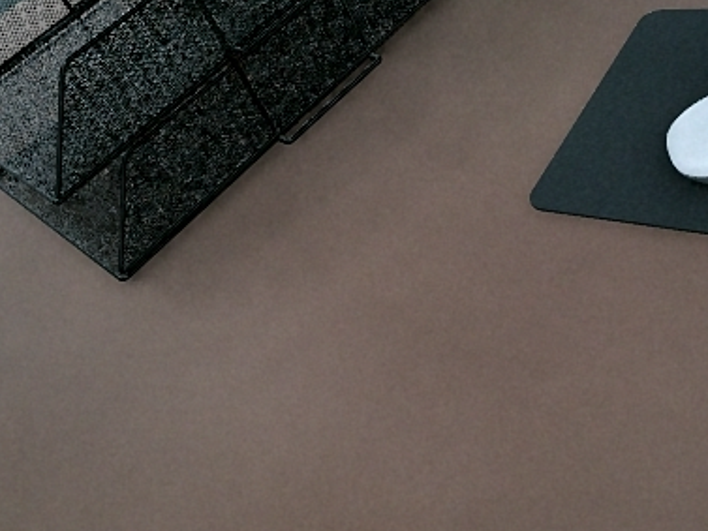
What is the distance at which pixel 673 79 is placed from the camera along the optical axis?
0.447 meters

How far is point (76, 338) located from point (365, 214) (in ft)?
0.618

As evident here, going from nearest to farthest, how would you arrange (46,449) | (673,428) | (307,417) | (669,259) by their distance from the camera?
(673,428) → (669,259) → (307,417) → (46,449)

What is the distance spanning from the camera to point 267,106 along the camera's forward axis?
557 millimetres

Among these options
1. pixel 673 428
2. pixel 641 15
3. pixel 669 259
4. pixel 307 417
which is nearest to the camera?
pixel 673 428

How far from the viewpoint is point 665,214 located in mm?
386

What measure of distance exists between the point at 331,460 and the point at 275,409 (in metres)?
0.047

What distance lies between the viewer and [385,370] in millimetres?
398

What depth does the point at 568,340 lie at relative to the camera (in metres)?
0.365

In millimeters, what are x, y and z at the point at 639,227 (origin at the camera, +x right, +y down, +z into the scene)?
(131, -17, 391)

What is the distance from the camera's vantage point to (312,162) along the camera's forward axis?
21.29 inches

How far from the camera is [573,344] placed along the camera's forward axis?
363 mm

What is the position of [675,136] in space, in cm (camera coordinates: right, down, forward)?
(15.1, -6.1, 40.0)

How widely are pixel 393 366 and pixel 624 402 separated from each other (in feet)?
0.354

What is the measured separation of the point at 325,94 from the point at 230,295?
0.171m

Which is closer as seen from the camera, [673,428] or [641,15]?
[673,428]

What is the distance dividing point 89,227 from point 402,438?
325mm

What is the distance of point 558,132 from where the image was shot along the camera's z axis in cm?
46.1

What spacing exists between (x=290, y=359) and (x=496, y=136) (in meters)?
0.171

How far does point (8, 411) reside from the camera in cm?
49.7

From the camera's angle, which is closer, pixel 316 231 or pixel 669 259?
pixel 669 259

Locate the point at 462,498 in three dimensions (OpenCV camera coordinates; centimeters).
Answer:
(4.3, 9.0, 33.6)

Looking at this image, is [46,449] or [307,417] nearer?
[307,417]
